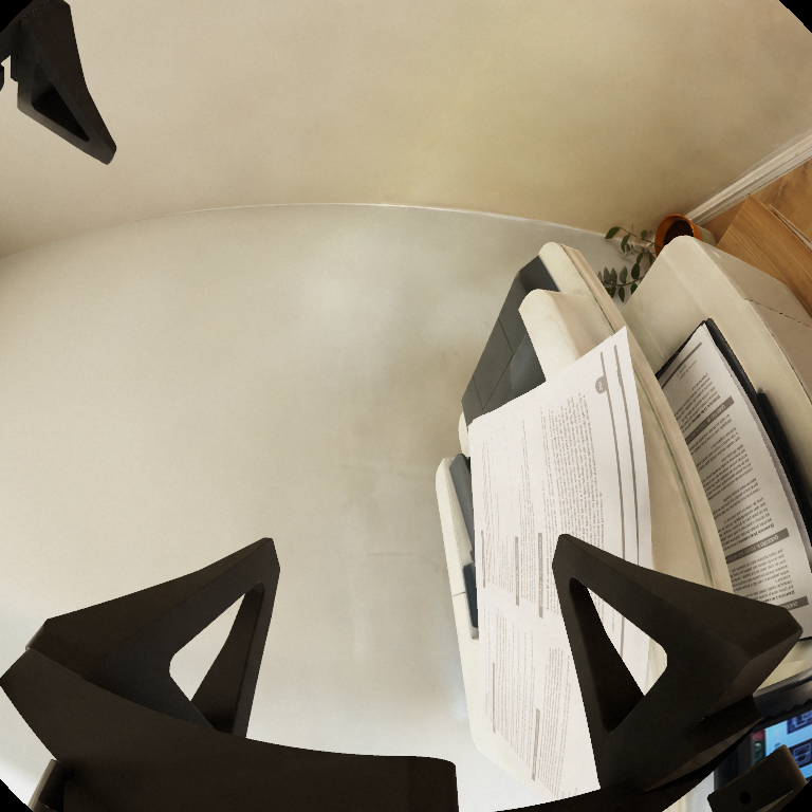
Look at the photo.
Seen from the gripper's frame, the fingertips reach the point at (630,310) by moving 187 mm to the right, 68 mm up and 201 mm forward.
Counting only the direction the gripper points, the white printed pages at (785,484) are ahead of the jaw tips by 25 mm.
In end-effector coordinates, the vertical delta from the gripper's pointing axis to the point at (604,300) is 74 mm up.
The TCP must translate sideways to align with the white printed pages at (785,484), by 210 mm to the right.
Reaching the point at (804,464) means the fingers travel 217 mm to the right, 9 mm up and 20 mm forward.
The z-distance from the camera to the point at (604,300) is 230 mm.
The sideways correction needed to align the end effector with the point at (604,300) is 132 mm to the right.
